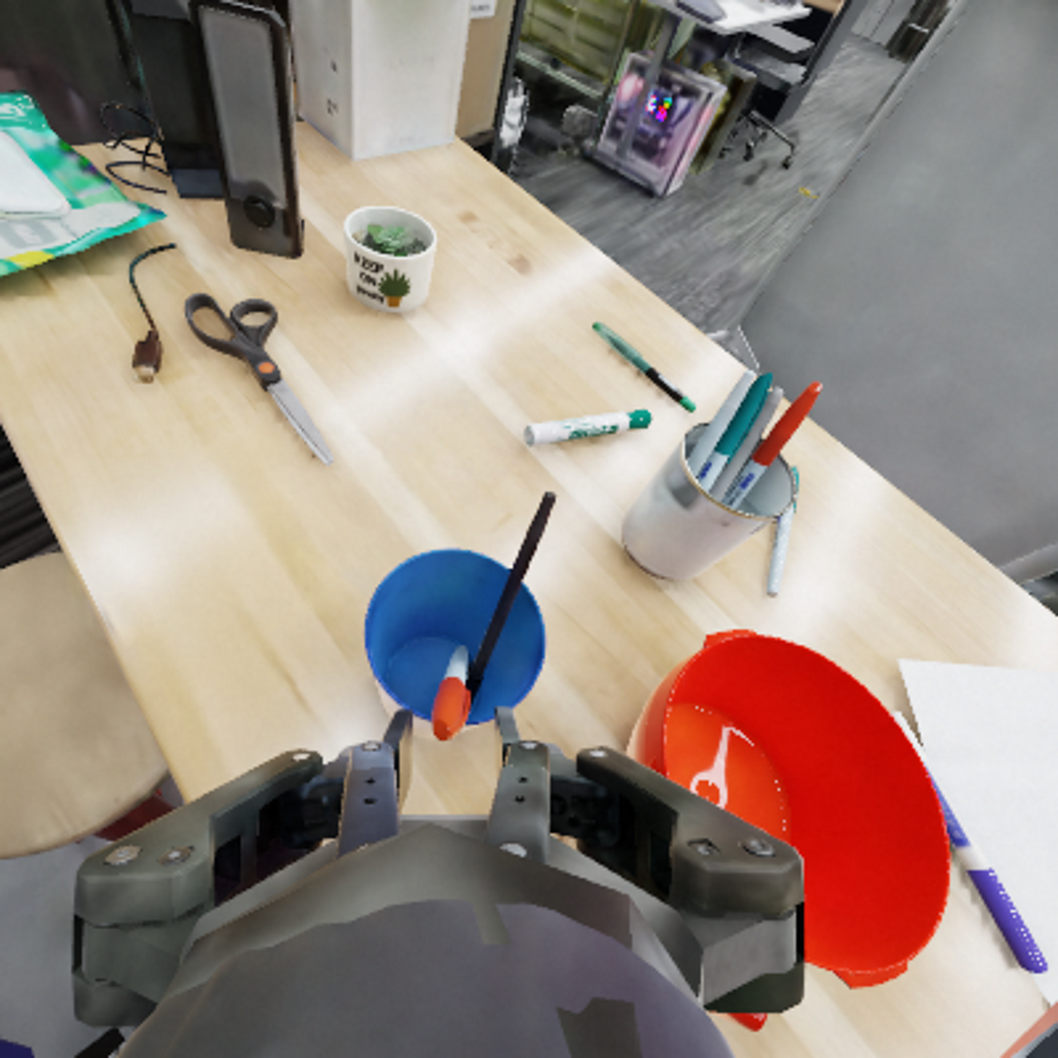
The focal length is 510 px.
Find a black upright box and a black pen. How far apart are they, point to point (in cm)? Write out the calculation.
Black upright box: pixel (252, 138), depth ≈ 41.2 cm
Black pen: pixel (495, 630), depth ≈ 25.0 cm
Offset across the image ≈ 41.4 cm
Depth offset = 41.2 - 25.0 = 16.2 cm
Straight-line distance = √(offset across the image² + depth offset²) = √(41.4² + 16.2²) = 44.5 cm
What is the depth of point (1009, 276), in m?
1.05
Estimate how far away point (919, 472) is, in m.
1.21
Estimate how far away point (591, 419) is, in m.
0.42
